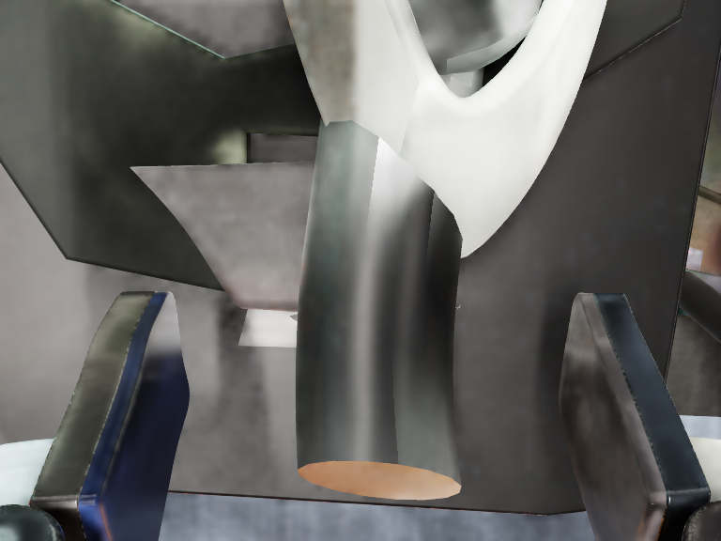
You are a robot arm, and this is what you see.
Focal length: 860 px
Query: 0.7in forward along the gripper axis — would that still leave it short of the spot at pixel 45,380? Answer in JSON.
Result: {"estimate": true}
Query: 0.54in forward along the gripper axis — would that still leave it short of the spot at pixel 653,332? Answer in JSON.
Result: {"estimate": true}
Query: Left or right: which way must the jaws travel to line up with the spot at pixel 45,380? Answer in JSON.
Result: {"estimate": "left"}
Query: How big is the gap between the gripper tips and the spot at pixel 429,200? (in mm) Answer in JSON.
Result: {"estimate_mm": 20}
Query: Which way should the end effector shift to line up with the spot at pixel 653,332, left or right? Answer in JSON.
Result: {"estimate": "right"}
